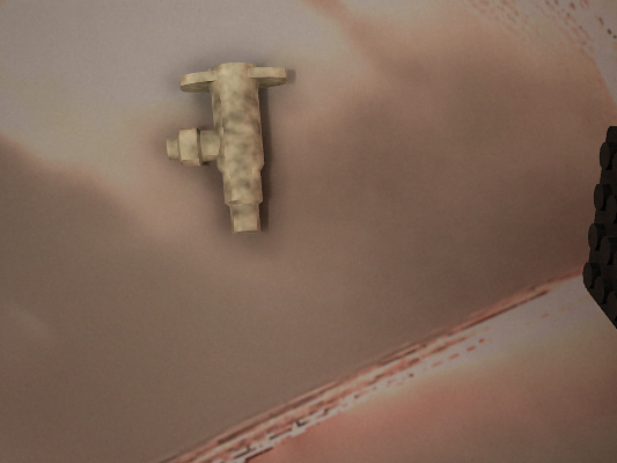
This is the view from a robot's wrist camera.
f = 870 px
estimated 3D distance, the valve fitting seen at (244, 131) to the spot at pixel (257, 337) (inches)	2.4
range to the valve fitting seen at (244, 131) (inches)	10.0
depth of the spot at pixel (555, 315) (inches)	10.3
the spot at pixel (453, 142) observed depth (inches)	10.6
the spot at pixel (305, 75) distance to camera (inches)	10.6
